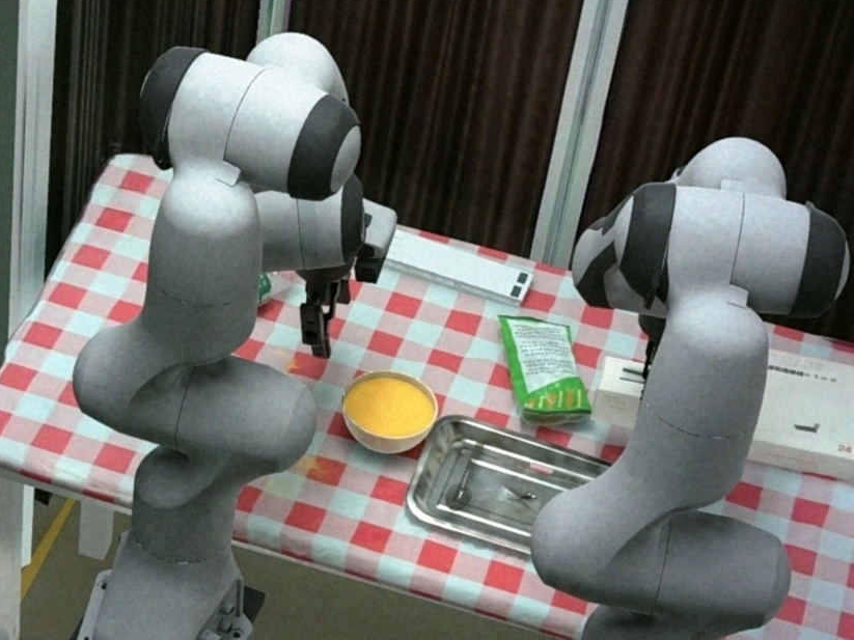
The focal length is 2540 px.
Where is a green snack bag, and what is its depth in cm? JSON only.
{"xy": [529, 354], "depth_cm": 315.4}
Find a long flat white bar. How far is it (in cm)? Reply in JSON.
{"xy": [406, 261], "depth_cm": 328.8}
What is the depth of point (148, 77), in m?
2.42
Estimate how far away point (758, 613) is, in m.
2.47
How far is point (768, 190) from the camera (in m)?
2.44
